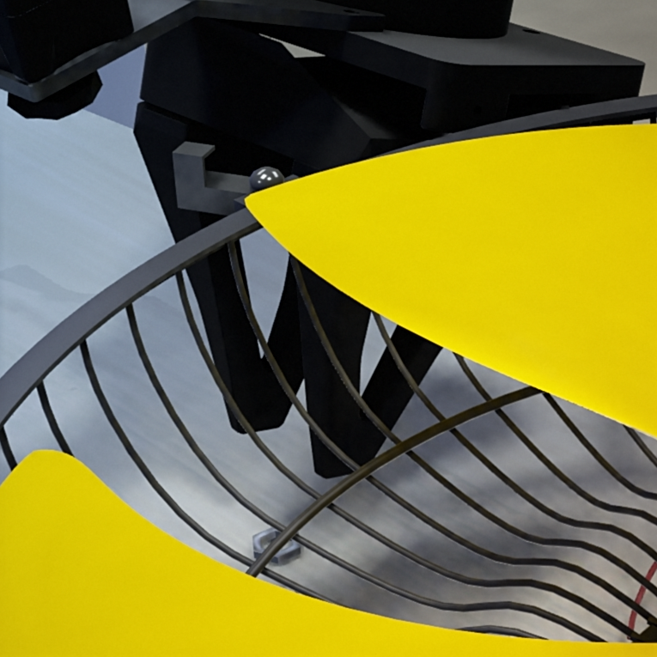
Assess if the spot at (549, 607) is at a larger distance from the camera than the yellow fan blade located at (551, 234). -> yes
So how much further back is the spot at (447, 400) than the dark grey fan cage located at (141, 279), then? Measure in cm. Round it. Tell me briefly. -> 19 cm farther.
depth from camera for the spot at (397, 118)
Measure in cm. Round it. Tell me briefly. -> About 44 cm.
